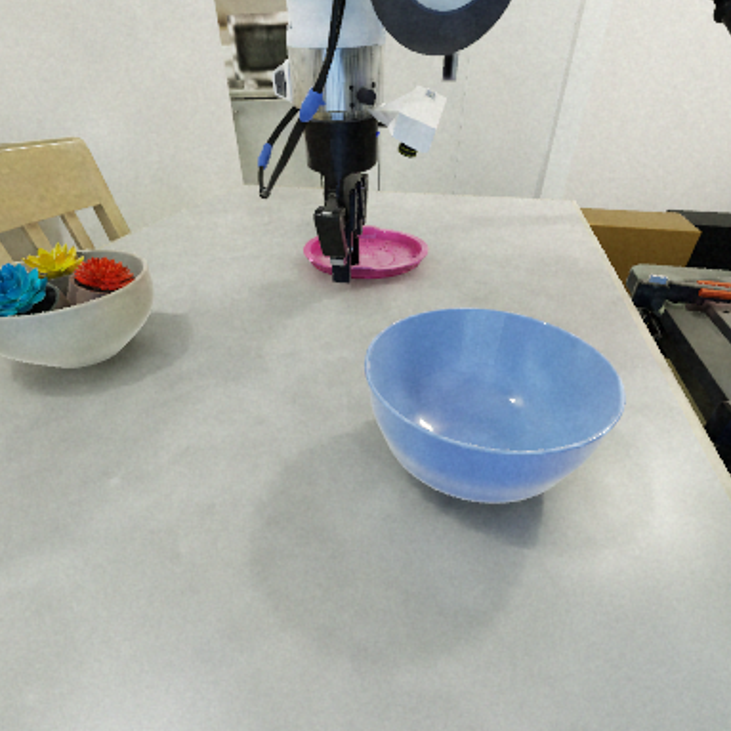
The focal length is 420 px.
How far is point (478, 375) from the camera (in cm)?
33.0
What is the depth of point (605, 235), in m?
1.97
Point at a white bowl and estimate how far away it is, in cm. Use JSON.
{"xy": [96, 338], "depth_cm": 34.7}
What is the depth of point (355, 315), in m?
0.47
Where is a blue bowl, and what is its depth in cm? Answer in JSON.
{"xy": [468, 428], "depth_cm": 31.0}
